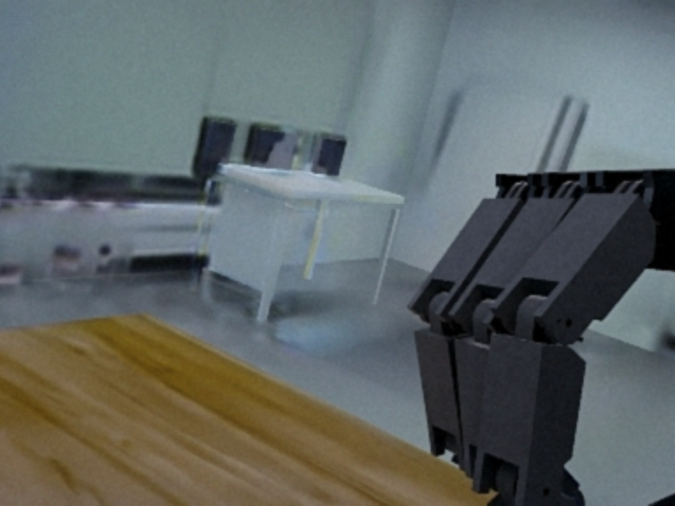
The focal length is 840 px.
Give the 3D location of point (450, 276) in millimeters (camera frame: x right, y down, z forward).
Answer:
(47, 10, 345)

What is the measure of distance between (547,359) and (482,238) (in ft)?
0.277

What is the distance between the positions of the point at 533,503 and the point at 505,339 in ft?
0.179

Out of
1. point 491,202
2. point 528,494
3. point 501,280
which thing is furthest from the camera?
point 491,202

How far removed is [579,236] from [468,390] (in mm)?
75

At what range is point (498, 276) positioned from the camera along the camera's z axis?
31.9cm

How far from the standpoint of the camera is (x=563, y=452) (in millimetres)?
280

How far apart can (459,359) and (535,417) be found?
58mm

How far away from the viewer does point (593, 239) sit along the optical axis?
286 mm

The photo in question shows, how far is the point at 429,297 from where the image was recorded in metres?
0.356

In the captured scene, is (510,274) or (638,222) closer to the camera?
(638,222)

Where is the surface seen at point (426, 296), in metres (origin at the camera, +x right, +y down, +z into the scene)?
(0.038, 0.018, 0.355)

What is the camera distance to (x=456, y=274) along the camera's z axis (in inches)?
13.50

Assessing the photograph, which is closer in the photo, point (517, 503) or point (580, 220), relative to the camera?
point (517, 503)

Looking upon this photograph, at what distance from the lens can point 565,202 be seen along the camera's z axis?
1.049 feet

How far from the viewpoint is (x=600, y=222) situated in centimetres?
29.2

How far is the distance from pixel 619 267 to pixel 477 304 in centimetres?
6.0

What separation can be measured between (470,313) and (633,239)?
0.069 m

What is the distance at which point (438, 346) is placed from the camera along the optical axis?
341 millimetres

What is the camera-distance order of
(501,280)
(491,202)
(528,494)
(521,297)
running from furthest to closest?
(491,202) → (501,280) → (521,297) → (528,494)

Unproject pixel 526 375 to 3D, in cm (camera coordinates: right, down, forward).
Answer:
(6.3, 4.1, 27.7)

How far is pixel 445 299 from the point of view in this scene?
336 millimetres

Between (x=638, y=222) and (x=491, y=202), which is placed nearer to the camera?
(x=638, y=222)
